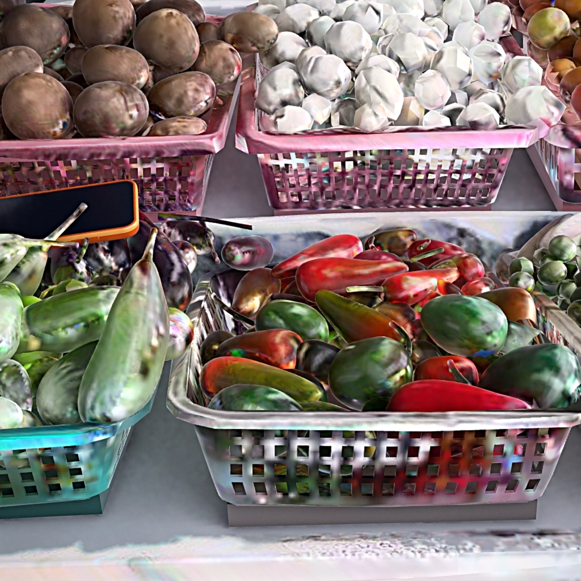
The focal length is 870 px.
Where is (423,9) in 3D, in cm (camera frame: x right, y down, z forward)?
(15.7, -33.2, 102.2)

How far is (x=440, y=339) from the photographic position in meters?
0.642

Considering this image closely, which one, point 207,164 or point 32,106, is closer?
point 32,106

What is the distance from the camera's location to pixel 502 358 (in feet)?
1.921

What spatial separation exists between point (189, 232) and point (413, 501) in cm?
33.7

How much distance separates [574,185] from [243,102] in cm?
35.4

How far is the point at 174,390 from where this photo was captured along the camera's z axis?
55.2 cm

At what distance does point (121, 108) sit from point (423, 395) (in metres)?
0.409

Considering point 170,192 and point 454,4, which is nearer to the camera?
point 170,192

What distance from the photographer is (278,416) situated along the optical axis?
514mm

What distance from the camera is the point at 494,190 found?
862mm

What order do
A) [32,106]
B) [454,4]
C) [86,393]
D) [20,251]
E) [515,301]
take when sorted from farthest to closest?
[454,4]
[32,106]
[515,301]
[20,251]
[86,393]

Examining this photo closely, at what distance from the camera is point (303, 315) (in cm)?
67.2

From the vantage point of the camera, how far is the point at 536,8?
1.020m

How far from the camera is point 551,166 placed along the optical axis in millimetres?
901

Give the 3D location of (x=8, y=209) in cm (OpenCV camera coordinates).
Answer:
(-23.7, -6.8, 72.8)

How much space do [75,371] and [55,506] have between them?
0.303 feet
